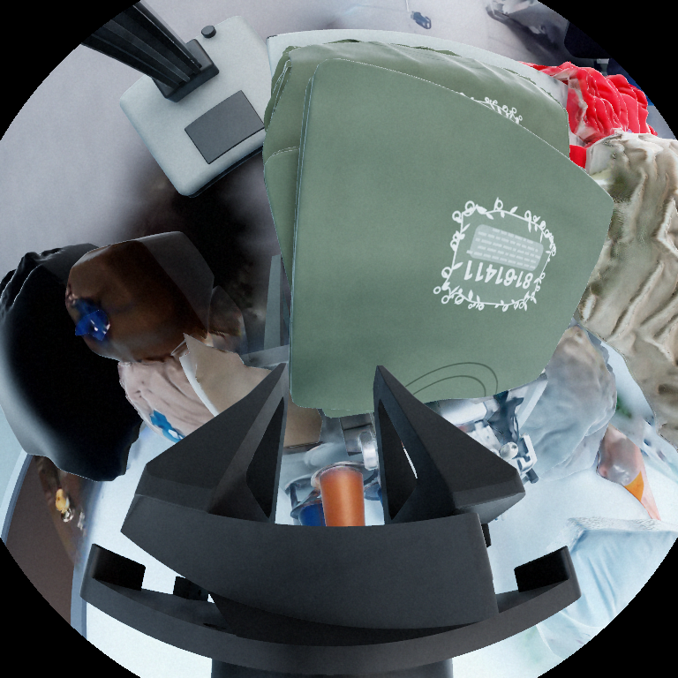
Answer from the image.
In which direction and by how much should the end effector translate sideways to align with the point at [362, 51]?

26 millimetres right.

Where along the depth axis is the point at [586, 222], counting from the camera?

149 millimetres.

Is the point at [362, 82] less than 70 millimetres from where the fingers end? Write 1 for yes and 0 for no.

0

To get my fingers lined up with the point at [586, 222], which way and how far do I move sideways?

221 millimetres right.

